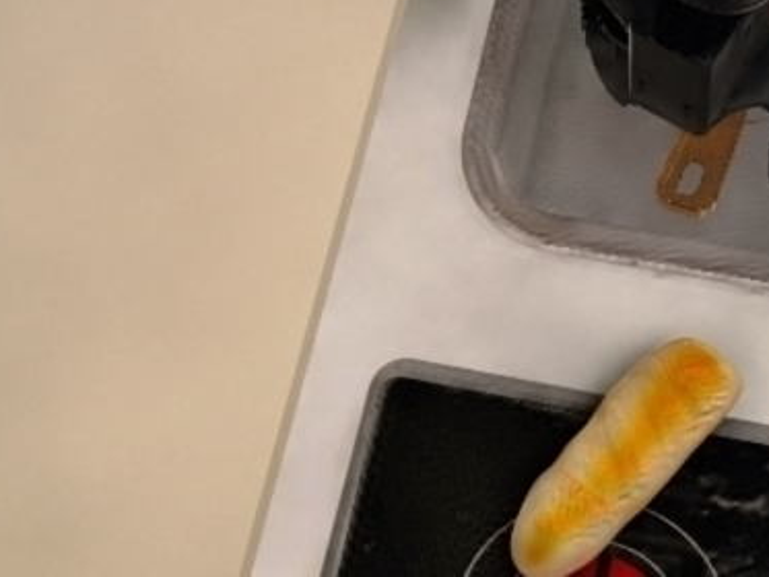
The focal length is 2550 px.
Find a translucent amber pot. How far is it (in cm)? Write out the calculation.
Position in the image: (718, 163)
Opposite edges: (674, 147), (727, 167)
Apparent size = √((727 − 674)² + (167 − 147)²) = 57 px
Physical size ≈ 2.1 cm
Distance = focal length × physical size ÷ apparent size = 2550 × 2.1 ÷ 57 = 93.9 cm
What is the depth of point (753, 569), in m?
0.838
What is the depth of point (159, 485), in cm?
41.0
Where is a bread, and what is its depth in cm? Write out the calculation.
Position in the image: (644, 423)
Opposite edges: (519, 571), (714, 350)
Apparent size = √((714 − 519)² + (571 − 350)²) = 295 px
Physical size ≈ 9.9 cm
Distance = focal length × physical size ÷ apparent size = 2550 × 9.9 ÷ 295 = 85.6 cm
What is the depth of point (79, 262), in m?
0.428
